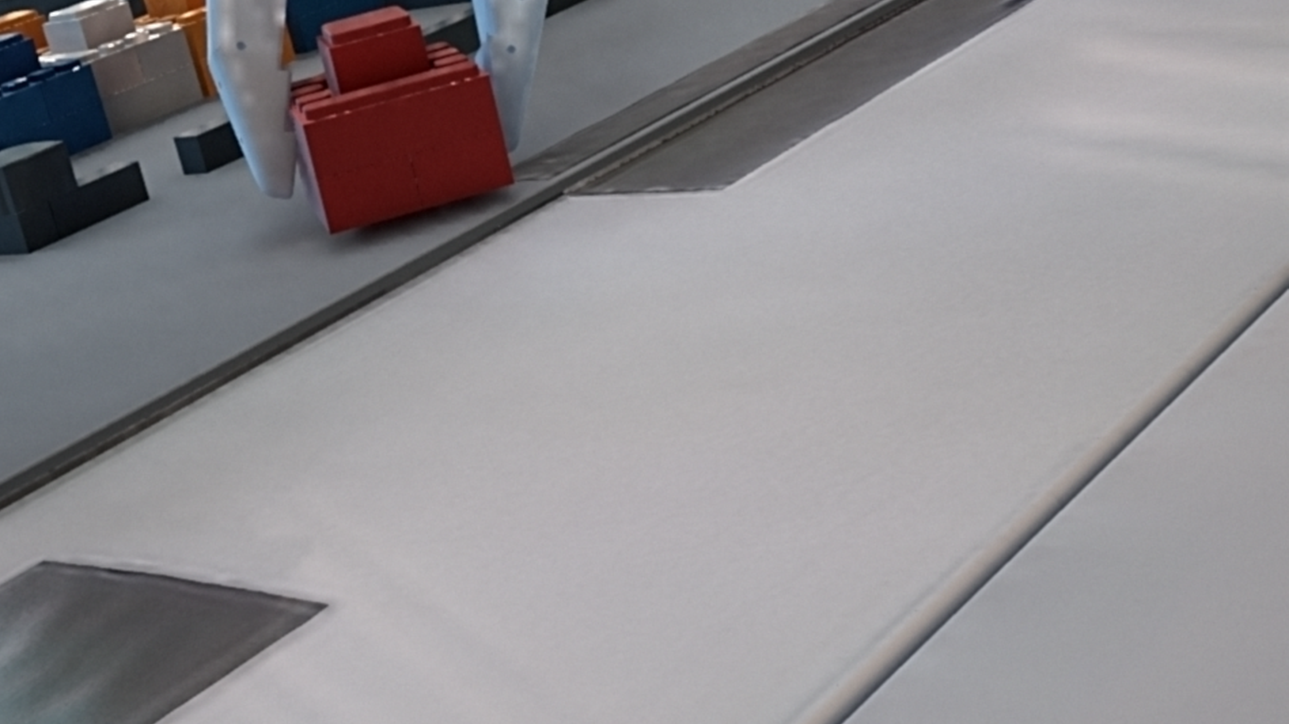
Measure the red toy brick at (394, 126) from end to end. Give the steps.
Physical size: about 3.5 cm
Opposite edges: (364, 13), (417, 210)
Apparent size = sqrt((417 - 364)^2 + (210 - 13)^2) = 204 px
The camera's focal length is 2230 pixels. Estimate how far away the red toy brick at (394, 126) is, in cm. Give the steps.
Depth = focal length * physical size / apparent size = 2230 * 3.5 / 204 = 38.3 cm
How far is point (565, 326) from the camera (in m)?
0.302
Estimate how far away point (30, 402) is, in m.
0.325
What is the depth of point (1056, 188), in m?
0.303
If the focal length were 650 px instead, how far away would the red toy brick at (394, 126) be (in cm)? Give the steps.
Depth = focal length * physical size / apparent size = 650 * 3.5 / 204 = 11.2 cm
